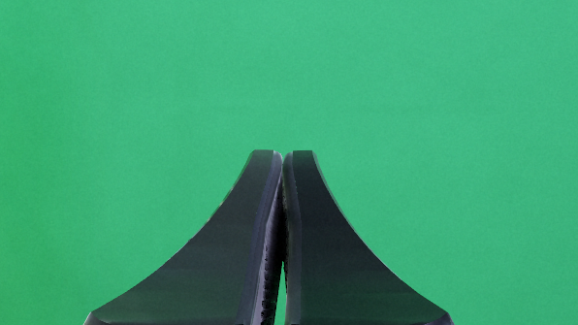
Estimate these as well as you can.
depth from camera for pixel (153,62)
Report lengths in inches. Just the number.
21.1

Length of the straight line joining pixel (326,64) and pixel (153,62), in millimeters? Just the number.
128

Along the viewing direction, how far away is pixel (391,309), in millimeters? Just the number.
96

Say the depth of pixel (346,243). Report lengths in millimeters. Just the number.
118

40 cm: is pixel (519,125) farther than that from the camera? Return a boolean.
True

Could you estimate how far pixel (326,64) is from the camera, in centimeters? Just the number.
53.4

